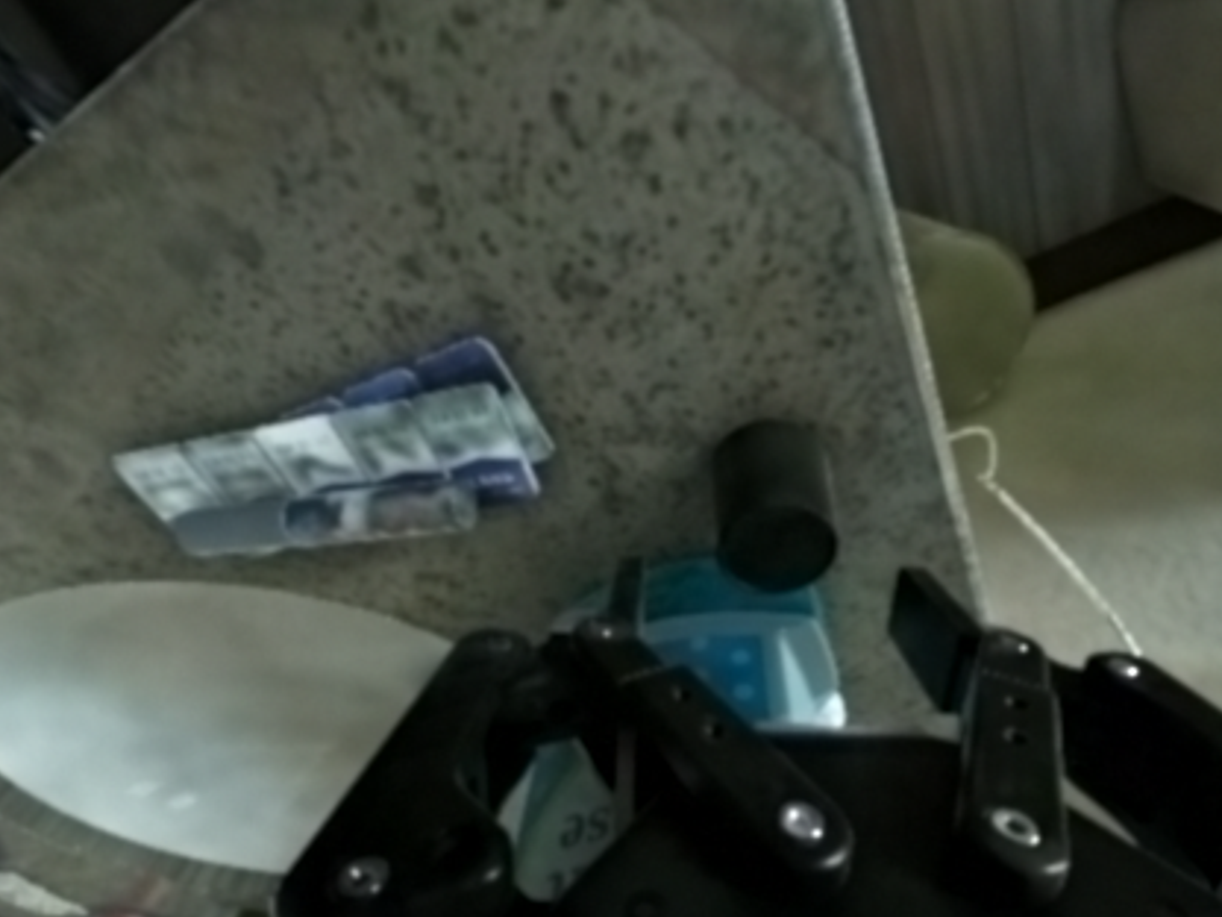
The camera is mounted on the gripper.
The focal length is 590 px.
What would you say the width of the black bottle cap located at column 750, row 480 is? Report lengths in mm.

39 mm

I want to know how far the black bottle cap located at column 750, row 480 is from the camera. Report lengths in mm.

185 mm

